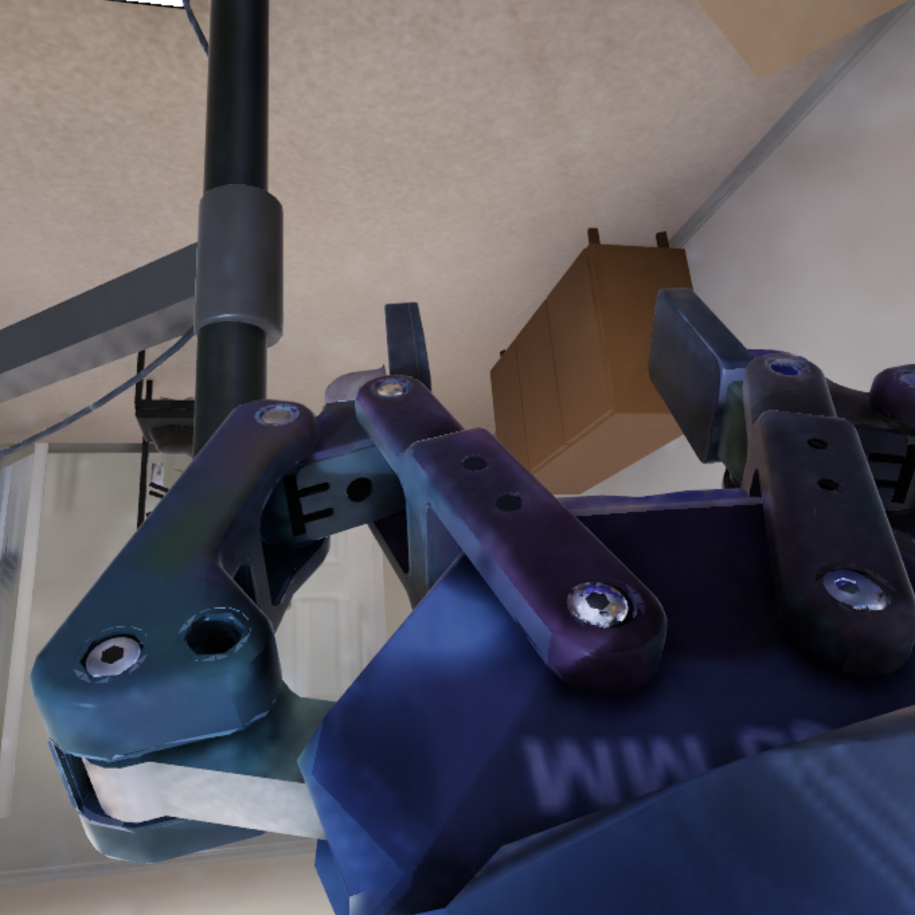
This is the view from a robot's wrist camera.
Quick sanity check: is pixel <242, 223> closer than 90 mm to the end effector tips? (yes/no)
No

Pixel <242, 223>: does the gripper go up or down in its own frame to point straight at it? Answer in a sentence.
To aim directly at pixel <242, 223>, the end effector must shift, in its own frame, down.

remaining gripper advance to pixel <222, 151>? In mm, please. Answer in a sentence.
Along the tool axis, pixel <222, 151> sits beyond the tool tip by 175 mm.

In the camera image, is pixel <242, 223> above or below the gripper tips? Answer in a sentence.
Pixel <242, 223> appears above the gripper tips in the camera image.

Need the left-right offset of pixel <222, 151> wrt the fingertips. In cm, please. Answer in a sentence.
Seen from the wrist camera, pixel <222, 151> is offset from the fingertips by 9.7 cm to the left.

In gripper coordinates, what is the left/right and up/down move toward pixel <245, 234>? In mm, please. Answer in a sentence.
To line the gripper up with pixel <245, 234> in its own frame, it should move 86 mm to the left and 21 mm down.

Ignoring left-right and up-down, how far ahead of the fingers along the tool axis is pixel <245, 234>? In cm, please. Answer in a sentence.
The forward distance from the fingertips along the tool axis to pixel <245, 234> is 14.2 cm.

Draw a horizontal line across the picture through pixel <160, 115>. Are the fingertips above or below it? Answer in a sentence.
The fingertips appear below pixel <160, 115> in the picture.

